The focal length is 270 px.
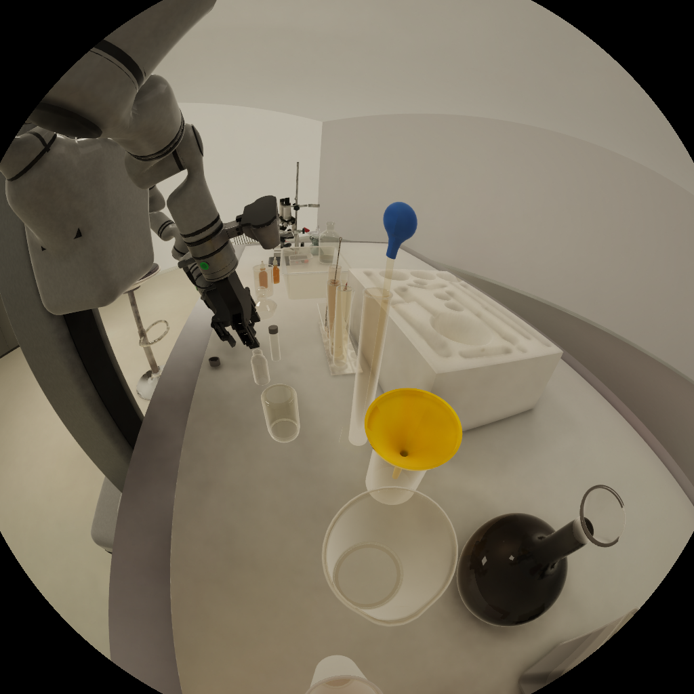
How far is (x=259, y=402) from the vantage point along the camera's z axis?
47.6 cm

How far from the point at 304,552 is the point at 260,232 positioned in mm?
394

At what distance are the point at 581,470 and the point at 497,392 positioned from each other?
0.259 meters

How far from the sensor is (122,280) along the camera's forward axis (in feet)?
1.004

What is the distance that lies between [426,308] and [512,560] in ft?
1.495

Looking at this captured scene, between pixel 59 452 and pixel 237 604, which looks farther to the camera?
pixel 59 452

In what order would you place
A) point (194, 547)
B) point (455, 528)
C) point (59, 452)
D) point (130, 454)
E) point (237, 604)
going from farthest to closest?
point (59, 452) → point (130, 454) → point (455, 528) → point (194, 547) → point (237, 604)

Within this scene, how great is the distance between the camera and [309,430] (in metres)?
0.433

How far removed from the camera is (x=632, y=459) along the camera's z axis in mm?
332

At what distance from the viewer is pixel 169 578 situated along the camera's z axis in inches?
7.65

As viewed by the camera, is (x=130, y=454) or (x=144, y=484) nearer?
(x=144, y=484)

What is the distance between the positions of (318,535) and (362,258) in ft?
4.342

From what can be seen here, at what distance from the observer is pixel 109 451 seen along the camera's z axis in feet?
1.459

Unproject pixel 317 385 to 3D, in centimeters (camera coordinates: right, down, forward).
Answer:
(-5.8, 7.7, 52.9)

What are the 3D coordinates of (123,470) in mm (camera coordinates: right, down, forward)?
(-588, 324, 489)

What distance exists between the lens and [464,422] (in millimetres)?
427

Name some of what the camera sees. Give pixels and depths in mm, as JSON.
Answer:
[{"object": "tall clear cylinder", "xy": [375, 345], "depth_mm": 308}, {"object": "large plastic beaker", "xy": [396, 539], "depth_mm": 250}, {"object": "yellow plastic funnel", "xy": [425, 442], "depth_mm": 304}, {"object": "clear glass test tube", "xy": [343, 333], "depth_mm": 523}, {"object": "dark round glass flask", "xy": [529, 554], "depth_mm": 171}, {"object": "clear cylindrical container", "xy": [281, 419], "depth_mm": 373}]

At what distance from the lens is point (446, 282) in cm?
66.8
